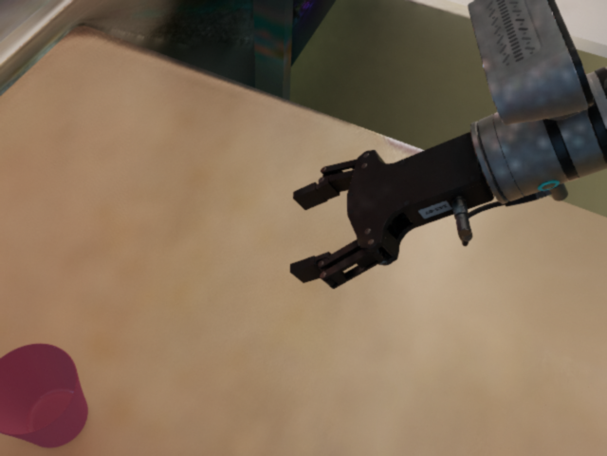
Input: What's the depth of the purple cup @ column 44, row 396 in this frame?
Output: About 544 millimetres
Input: Which has the larger depth value, the surface at column 366, row 218 or the surface at column 580, row 65?
Output: The surface at column 366, row 218
Input: The surface at column 390, row 191 to the purple cup @ column 44, row 396, how far?
Output: About 379 millimetres
Input: Can you tell how far the surface at column 390, row 191 is from the camera?
Output: About 401 millimetres
